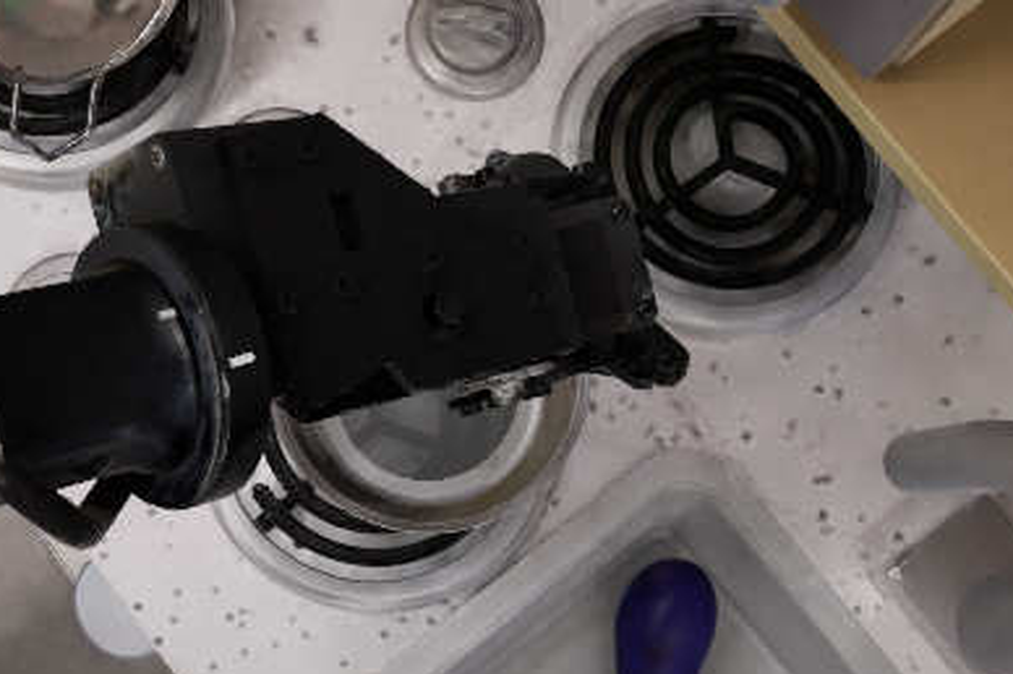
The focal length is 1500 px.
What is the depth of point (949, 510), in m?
0.562
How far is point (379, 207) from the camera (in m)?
0.263
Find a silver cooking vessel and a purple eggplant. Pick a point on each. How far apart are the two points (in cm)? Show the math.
Silver cooking vessel: at (24, 45), depth ≈ 55.8 cm
Purple eggplant: at (661, 623), depth ≈ 58.0 cm
Offset in the image plane ≈ 32.4 cm
Depth offset = 58.0 − 55.8 = 2.2 cm
Total distance = √(offset in the image plane² + depth offset²) = √(32.4² + 2.2²) = 32.5 cm
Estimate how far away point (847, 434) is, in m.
0.566
